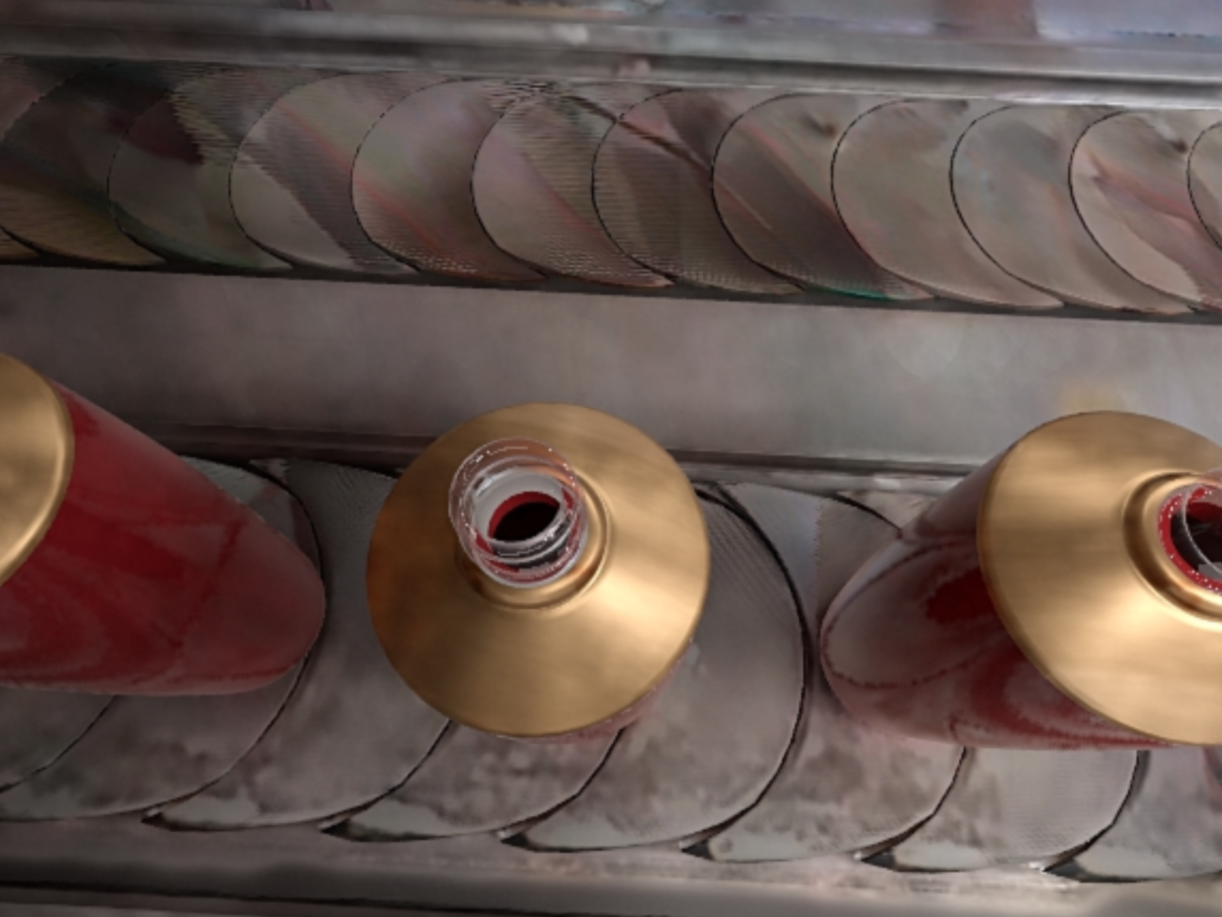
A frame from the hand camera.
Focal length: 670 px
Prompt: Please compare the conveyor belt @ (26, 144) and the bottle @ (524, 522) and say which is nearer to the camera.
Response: bottle

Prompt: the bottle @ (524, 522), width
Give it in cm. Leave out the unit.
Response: 7.6

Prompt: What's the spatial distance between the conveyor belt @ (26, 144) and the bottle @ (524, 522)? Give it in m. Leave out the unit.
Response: 0.475

